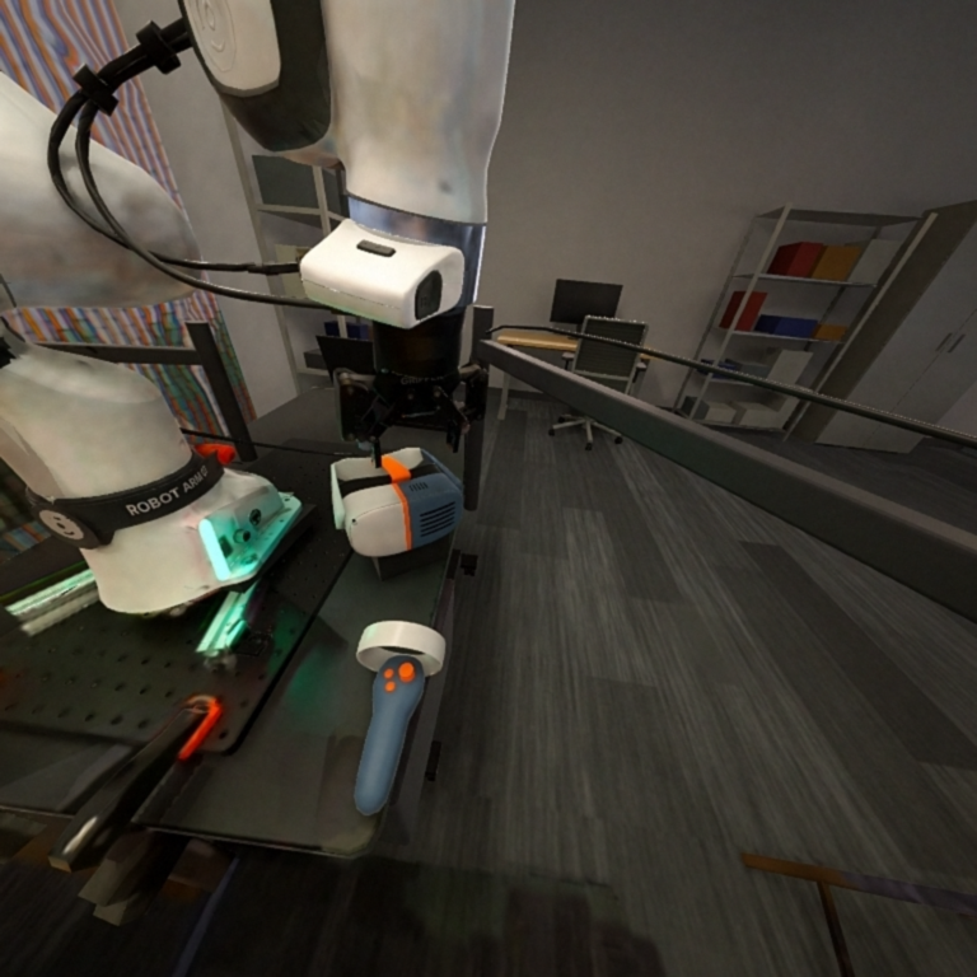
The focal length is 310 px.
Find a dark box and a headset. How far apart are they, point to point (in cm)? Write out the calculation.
Dark box: at (430, 552), depth ≈ 47.5 cm
Headset: at (406, 498), depth ≈ 39.1 cm
Gap in the image plane ≈ 8.9 cm
Depth gap = 47.5 - 39.1 = 8.4 cm
Total distance = √(gap in the image plane² + depth gap²) = √(8.9² + 8.4²) = 12.2 cm
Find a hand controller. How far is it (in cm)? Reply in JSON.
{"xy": [405, 692], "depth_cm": 30.6}
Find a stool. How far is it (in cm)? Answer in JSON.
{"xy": [958, 903], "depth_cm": 48.4}
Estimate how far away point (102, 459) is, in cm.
26.2
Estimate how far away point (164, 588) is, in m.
0.329
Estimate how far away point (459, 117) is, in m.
0.151
